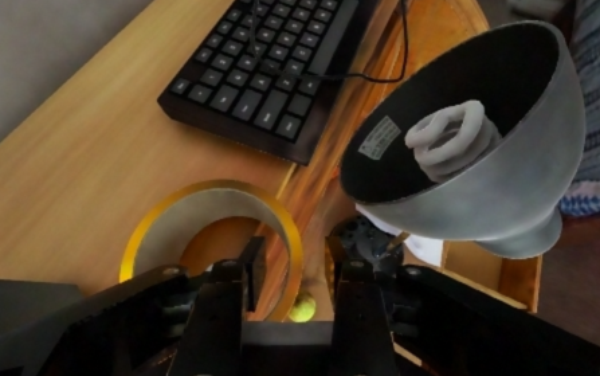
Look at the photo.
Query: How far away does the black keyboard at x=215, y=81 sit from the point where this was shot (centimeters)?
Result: 20.9 cm
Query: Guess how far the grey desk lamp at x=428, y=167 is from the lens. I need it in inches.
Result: 6.0 in
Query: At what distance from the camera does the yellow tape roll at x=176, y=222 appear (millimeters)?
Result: 150 mm
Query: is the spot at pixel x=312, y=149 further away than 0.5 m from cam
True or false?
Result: False
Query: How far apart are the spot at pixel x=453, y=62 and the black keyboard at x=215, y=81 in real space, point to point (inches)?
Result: 7.0 in
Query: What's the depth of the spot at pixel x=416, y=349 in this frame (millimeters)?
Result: 81 mm
